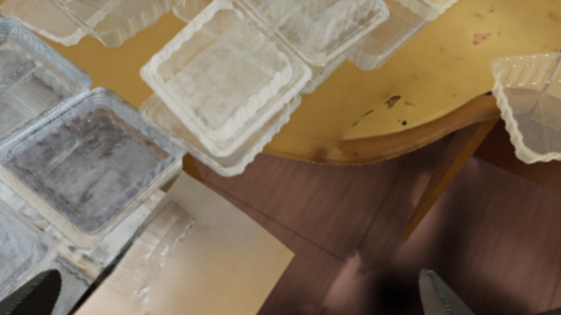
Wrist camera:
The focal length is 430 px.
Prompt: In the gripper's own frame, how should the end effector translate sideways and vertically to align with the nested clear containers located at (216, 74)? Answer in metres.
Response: left 0.046 m, down 0.029 m

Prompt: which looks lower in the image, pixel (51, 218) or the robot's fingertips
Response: the robot's fingertips

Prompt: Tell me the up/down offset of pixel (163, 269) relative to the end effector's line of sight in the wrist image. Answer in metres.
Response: down 0.190 m

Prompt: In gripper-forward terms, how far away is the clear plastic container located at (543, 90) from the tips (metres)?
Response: ~0.300 m

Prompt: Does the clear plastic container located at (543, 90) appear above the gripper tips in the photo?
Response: yes

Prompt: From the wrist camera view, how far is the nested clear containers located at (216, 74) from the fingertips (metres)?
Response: ~0.250 m

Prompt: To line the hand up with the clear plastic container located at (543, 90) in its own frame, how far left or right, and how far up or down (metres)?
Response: right 0.248 m, down 0.063 m

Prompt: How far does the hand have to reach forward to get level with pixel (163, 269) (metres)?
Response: ~0.200 m

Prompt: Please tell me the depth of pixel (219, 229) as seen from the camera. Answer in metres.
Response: ~0.400 m

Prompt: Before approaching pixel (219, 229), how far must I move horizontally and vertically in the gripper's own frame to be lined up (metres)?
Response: left 0.053 m, down 0.174 m

